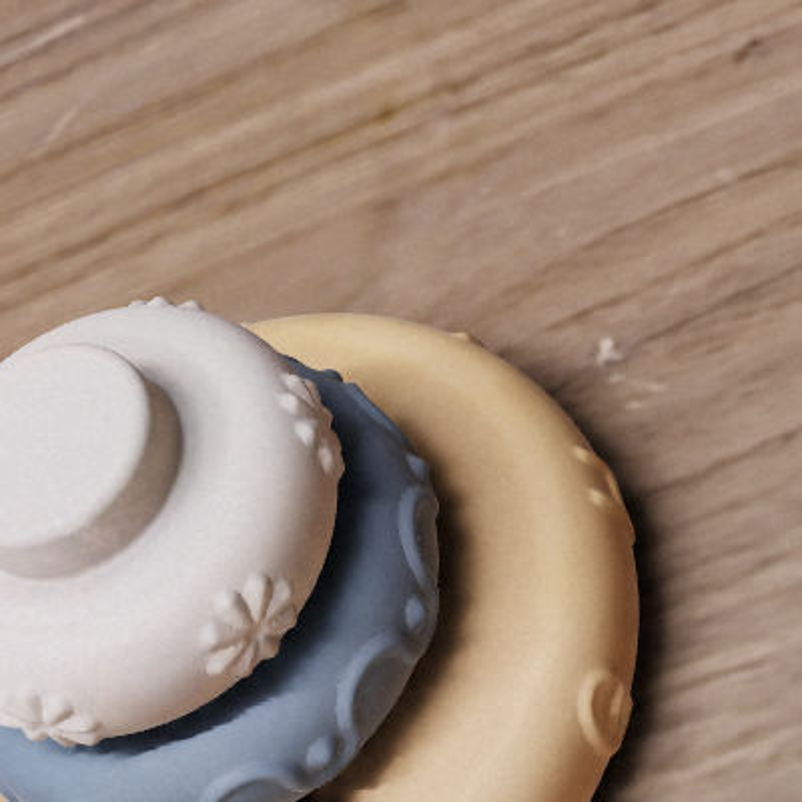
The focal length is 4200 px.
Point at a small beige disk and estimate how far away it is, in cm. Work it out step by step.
Location: (59, 572)
Opposite edges: (9, 727), (228, 320)
Apparent span = √((228 - 9)² + (727 - 320)²) = 462 px
Real span ≈ 5.1 cm
Distance = focal length × real span / apparent span = 4200 × 5.1 / 462 = 46.4 cm
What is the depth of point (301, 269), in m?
0.54
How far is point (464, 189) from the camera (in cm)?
53.2
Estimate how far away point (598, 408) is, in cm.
50.4
